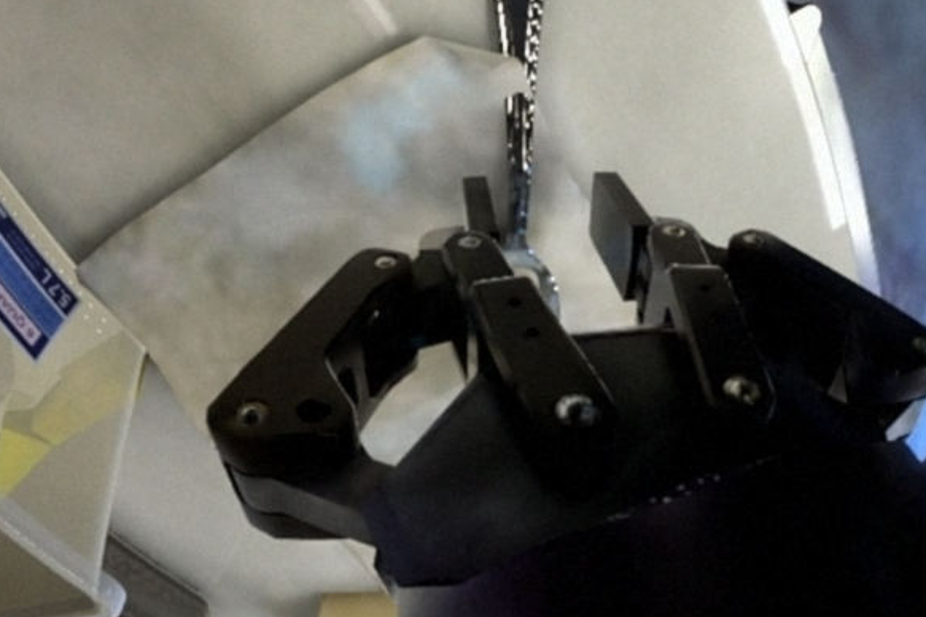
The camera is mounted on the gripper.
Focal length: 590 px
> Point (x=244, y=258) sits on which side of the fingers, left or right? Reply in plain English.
The lateral correction needed for point (x=244, y=258) is to the left.
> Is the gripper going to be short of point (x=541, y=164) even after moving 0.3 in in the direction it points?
Yep.
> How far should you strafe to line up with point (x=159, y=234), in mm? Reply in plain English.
Compared with the fingertips, point (x=159, y=234) sits off to the side by 125 mm to the left.
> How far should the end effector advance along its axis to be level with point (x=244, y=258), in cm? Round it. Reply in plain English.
In the pointing direction, the distance still to close between the jaws and point (x=244, y=258) is 2 cm.
